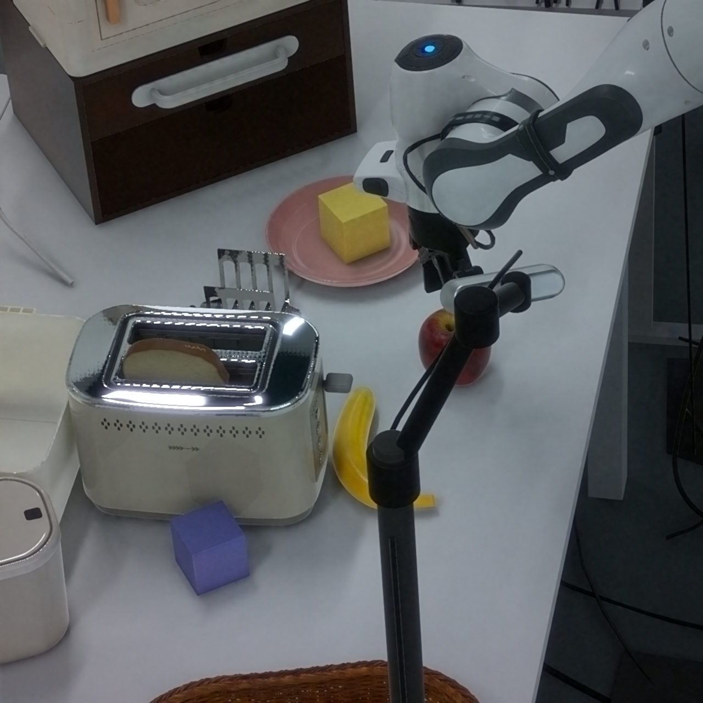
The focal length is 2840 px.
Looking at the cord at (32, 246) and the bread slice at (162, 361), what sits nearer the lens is the bread slice.
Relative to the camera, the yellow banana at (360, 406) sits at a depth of 10.0 ft.
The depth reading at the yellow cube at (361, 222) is 10.6 ft.
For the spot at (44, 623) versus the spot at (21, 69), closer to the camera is the spot at (44, 623).
